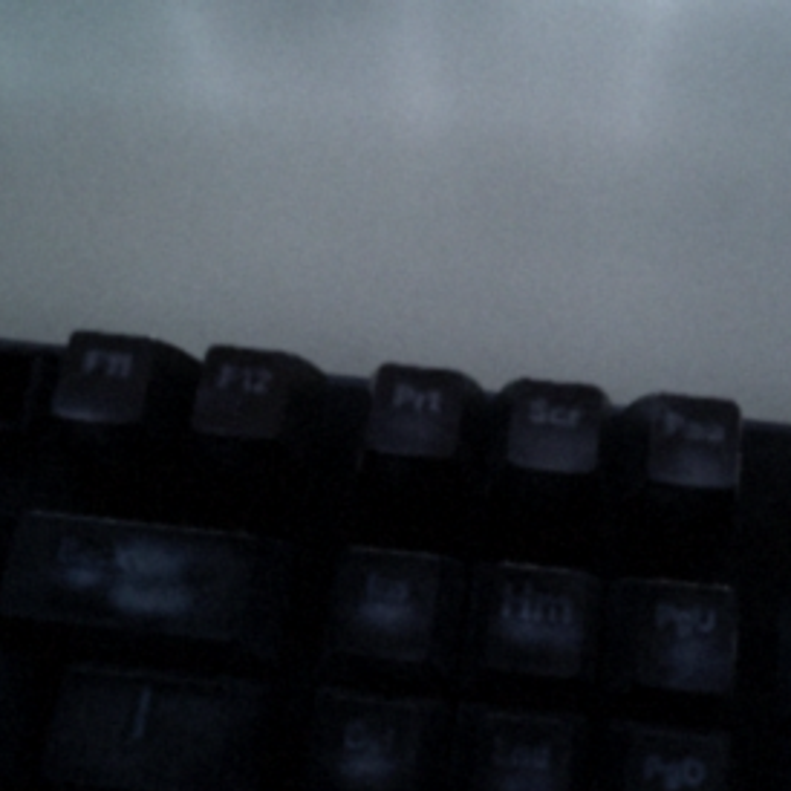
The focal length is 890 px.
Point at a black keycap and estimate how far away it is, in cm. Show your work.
Location: (131, 388)
Endpoints: (113, 464), (134, 335)
Apparent size = sqrt((134 - 113)^2 + (464 - 335)^2) = 131 px
True size ≈ 1.9 cm
Depth = focal length * true size / apparent size = 890 * 1.9 / 131 = 12.9 cm
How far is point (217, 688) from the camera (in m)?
0.11
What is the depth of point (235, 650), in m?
0.11
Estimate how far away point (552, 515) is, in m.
0.13
